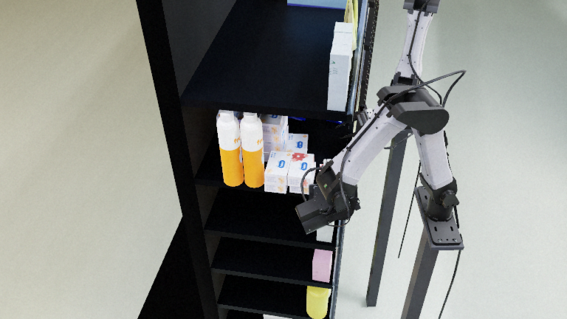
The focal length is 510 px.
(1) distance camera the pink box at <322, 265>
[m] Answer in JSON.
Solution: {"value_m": 1.61}
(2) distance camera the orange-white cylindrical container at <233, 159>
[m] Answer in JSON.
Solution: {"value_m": 1.35}
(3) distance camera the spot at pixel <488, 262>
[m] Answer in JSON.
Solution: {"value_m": 2.57}
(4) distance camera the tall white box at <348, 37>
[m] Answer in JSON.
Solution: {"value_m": 1.17}
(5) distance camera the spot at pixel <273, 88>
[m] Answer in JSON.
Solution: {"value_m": 1.28}
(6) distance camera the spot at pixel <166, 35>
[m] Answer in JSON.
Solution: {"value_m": 1.15}
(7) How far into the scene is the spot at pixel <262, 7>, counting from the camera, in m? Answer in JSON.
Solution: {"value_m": 1.64}
